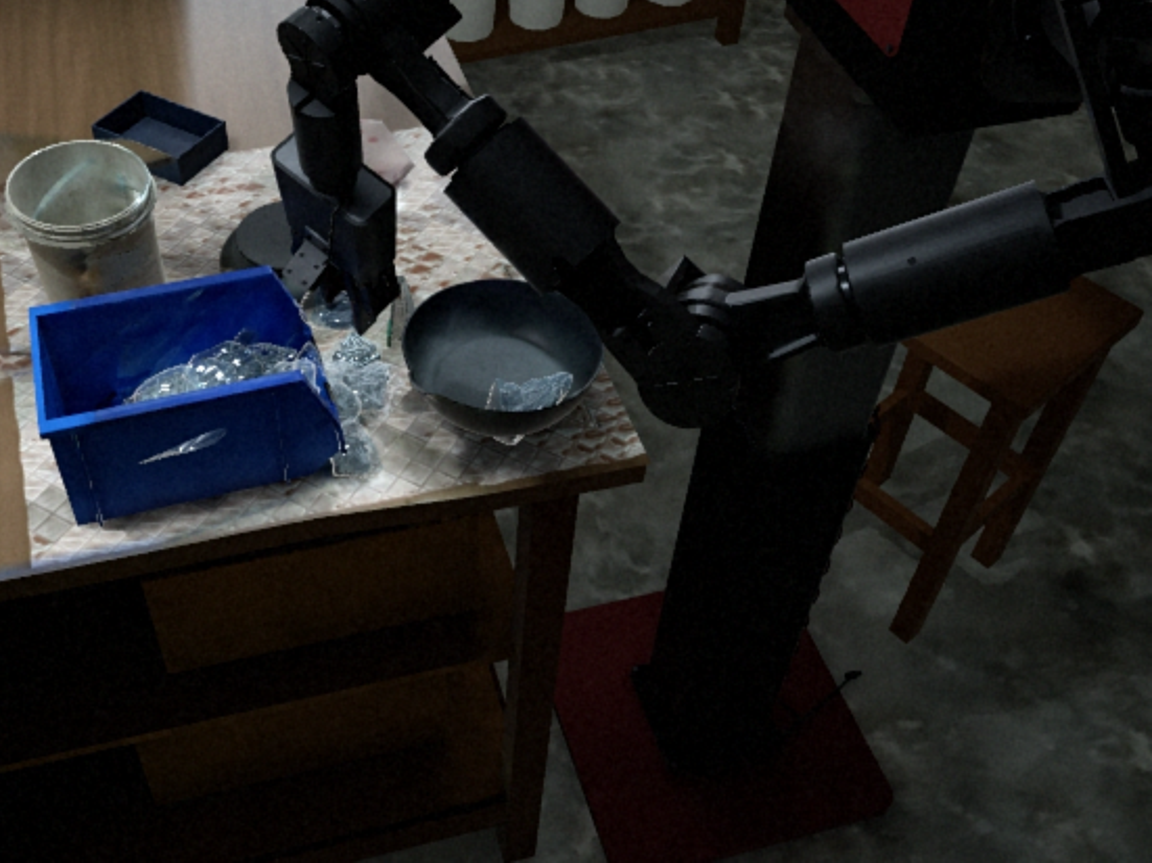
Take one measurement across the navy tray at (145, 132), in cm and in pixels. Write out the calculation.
Real span ≈ 14.4 cm
Edge pixels: (104, 117), (216, 158)
Span in pixels = sqrt((216 - 104)^2 + (158 - 117)^2) = 119 px
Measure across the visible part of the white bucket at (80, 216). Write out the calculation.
Real span ≈ 12.6 cm
Edge pixels: (17, 230), (154, 206)
Span in pixels = sqrt((154 - 17)^2 + (230 - 206)^2) = 139 px
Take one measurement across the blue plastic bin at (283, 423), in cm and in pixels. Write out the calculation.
Real span ≈ 19.7 cm
Edge pixels: (158, 284), (205, 497)
Span in pixels = sqrt((205 - 158)^2 + (497 - 284)^2) = 218 px
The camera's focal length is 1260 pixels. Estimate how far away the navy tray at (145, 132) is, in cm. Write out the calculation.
Distance from the camera = focal length * real span / span in pixels = 1260 * 14.4 / 119 = 152.5 cm
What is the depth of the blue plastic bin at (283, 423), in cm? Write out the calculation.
Distance from the camera = focal length * real span / span in pixels = 1260 * 19.7 / 218 = 113.9 cm
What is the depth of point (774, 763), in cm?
200.6
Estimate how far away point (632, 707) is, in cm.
207.0
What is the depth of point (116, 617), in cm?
154.2
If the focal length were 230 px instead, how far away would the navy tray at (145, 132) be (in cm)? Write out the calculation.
Distance from the camera = focal length * real span / span in pixels = 230 * 14.4 / 119 = 27.8 cm
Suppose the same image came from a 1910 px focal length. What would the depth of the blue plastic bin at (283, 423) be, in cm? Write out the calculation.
Distance from the camera = focal length * real span / span in pixels = 1910 * 19.7 / 218 = 172.6 cm
